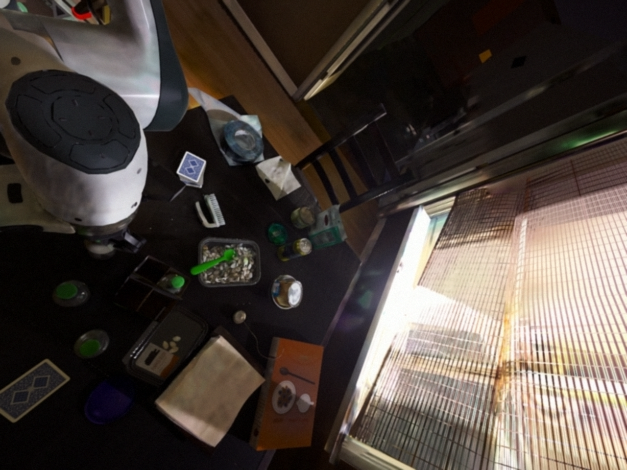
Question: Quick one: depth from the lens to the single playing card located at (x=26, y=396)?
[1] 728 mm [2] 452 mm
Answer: 2

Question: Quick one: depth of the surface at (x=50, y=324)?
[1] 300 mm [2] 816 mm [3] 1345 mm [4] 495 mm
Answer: 4

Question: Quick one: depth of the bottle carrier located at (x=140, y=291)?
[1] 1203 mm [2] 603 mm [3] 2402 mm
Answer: 2

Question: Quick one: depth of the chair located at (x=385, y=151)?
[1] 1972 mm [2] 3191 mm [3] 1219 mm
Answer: 3

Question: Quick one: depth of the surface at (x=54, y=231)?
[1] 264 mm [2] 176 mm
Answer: 1

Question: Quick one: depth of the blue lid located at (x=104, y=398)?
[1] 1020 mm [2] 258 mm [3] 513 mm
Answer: 3

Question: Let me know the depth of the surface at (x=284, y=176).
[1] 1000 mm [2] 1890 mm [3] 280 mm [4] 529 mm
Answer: 1

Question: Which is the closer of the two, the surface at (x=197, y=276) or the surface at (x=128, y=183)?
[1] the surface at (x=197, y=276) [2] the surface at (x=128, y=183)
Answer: 2

